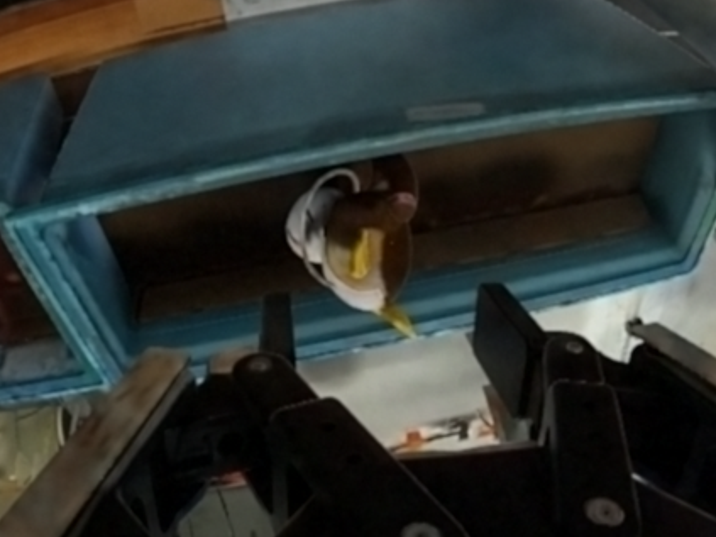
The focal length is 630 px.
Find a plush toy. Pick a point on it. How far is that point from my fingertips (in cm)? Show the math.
Where the fingertips would meet: pixel (383, 310), depth ~ 17.1 cm
Plush toy: pixel (364, 207), depth ~ 18.6 cm
Forward = object depth - fingertip depth = 18.6 - 17.1 = 1.5 cm
Right of the fingertips ~ -0.3 cm
Down from the fingertips ~ -3.0 cm
Total distance = sqrt(forward**2 + right**2 + down**2) = sqrt(1.5**2 + (-0.3)**2 + (-3.0)**2) = 3.4 cm
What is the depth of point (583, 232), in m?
0.250
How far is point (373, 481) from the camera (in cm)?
8.1
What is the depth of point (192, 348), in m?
0.247
